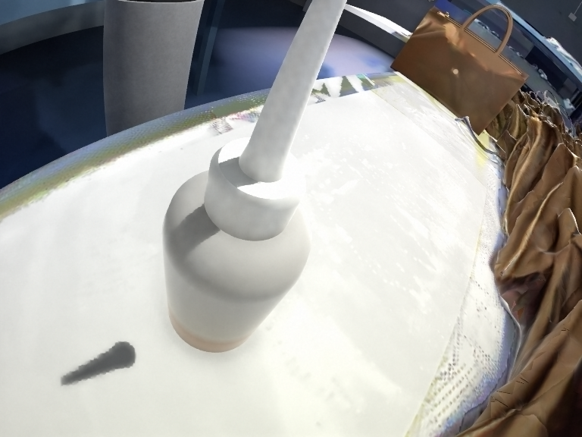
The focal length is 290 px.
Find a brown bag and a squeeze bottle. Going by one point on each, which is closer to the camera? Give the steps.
Brown bag: pixel (465, 70), depth ≈ 65.1 cm
Squeeze bottle: pixel (232, 291), depth ≈ 8.3 cm
Depths: 8.3 < 65.1
Answer: squeeze bottle
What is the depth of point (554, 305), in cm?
21.1
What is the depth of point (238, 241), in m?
0.08
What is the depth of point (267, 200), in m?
0.07
